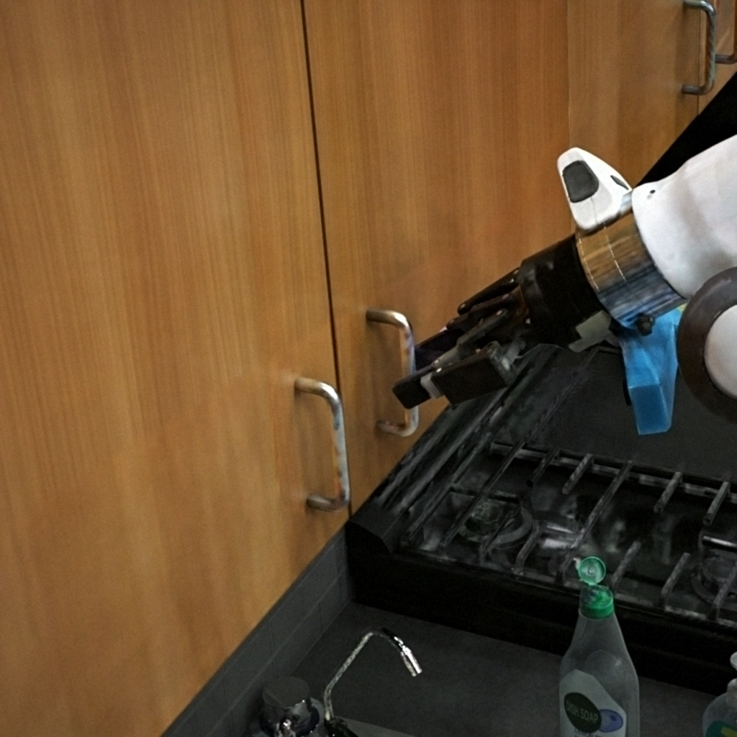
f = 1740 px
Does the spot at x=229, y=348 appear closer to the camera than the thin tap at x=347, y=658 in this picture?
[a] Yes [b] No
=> [a]
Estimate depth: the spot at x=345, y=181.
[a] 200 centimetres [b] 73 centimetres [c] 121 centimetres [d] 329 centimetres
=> [c]
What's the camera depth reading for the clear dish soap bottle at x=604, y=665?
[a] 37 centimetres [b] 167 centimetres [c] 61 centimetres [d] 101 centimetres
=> [b]
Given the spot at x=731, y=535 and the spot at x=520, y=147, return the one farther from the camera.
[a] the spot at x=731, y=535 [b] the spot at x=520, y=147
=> [a]
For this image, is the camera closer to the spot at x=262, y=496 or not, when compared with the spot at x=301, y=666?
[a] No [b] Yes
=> [b]
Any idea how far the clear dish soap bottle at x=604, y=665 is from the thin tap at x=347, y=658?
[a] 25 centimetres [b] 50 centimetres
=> [a]
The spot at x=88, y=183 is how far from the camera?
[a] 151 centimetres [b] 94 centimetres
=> [b]
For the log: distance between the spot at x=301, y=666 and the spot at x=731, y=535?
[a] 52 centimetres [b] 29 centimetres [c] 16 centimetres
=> [a]
